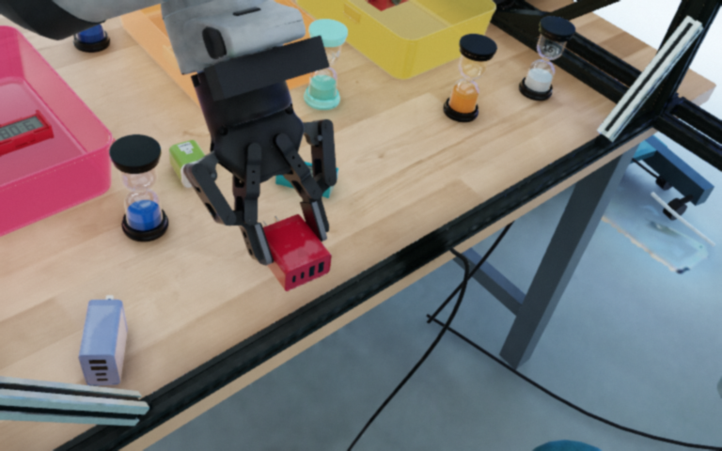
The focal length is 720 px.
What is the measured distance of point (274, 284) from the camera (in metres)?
0.705

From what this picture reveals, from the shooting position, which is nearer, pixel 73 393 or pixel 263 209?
pixel 73 393

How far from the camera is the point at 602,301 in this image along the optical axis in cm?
174.3

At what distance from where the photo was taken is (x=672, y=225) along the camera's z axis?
1.958m

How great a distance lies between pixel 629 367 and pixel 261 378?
32.01 inches

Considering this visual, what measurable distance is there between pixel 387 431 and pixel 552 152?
2.506 ft

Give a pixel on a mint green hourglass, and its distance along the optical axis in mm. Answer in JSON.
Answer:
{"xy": [324, 97], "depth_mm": 896}

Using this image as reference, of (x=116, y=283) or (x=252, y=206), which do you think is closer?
(x=252, y=206)

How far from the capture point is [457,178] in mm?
845

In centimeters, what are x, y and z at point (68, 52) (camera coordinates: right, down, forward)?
(-37.5, -22.2, 92.6)

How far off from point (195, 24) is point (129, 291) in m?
0.267

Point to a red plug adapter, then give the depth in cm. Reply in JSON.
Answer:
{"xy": [290, 256], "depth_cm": 62.5}

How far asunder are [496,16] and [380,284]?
1.864ft

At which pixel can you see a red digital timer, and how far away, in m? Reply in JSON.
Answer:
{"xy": [32, 128], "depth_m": 0.793}

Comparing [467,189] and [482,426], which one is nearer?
[467,189]

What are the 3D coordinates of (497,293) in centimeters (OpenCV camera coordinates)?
(29.0, 14.4, 153.2)

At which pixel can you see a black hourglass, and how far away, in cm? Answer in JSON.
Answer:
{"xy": [477, 52], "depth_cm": 85.0}

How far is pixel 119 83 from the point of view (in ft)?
2.934

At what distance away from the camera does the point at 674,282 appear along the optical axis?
1.810 m

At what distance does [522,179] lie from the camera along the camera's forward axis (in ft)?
2.713

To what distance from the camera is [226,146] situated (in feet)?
1.953

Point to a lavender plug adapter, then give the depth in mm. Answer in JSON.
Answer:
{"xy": [96, 359], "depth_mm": 580}
